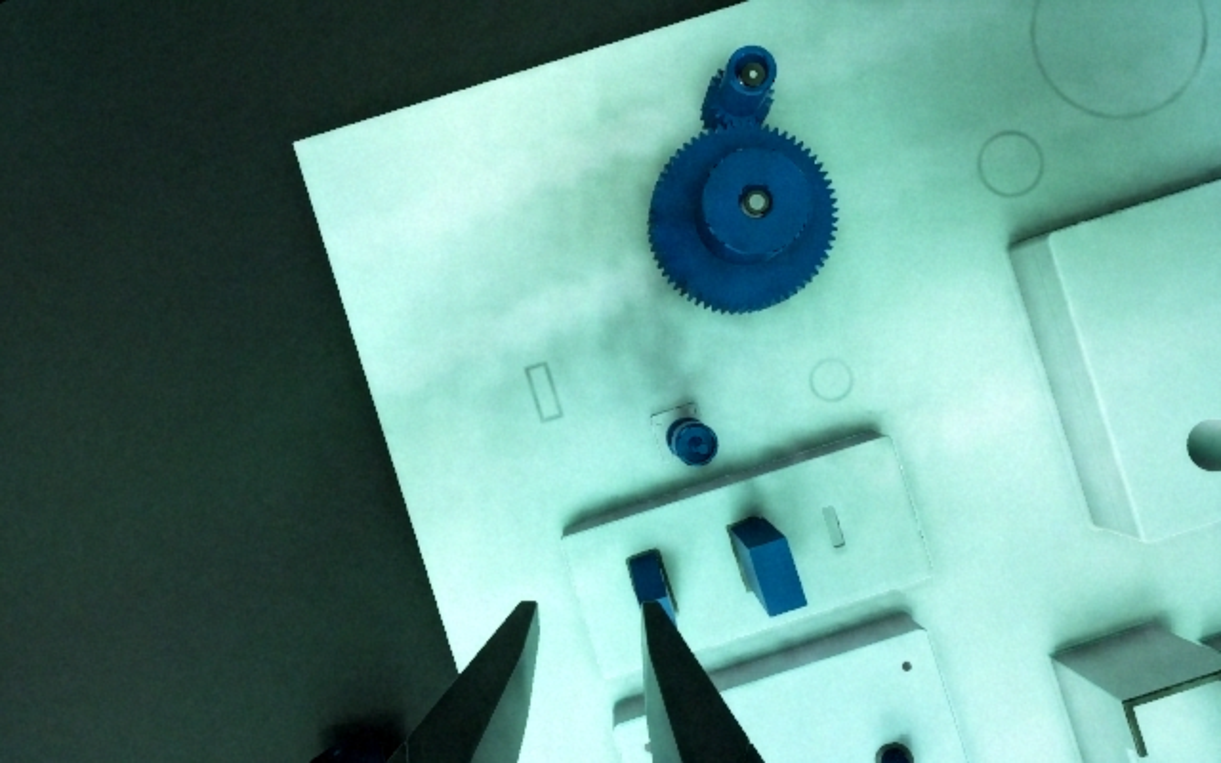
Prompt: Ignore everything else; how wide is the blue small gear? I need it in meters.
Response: 0.021 m

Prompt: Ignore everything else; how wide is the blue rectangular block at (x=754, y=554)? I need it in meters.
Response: 0.015 m

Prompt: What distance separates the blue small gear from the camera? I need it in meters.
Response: About 0.120 m from the camera.

